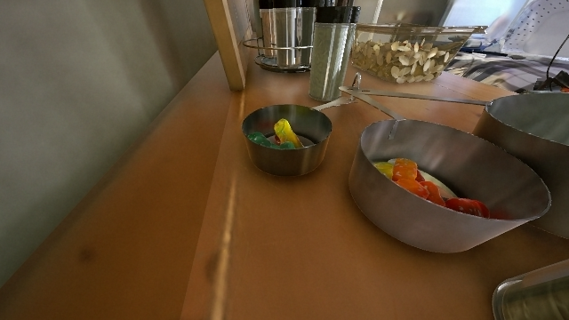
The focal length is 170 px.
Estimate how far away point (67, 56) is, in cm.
13.1
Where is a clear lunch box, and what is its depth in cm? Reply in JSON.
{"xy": [369, 56], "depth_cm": 30.4}
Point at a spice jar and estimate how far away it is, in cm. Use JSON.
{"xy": [327, 76], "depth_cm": 19.5}
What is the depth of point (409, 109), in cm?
19.8
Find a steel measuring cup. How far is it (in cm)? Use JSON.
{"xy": [499, 191], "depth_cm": 8.4}
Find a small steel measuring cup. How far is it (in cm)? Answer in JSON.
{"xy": [316, 139], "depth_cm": 14.5}
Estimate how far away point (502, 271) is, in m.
0.074
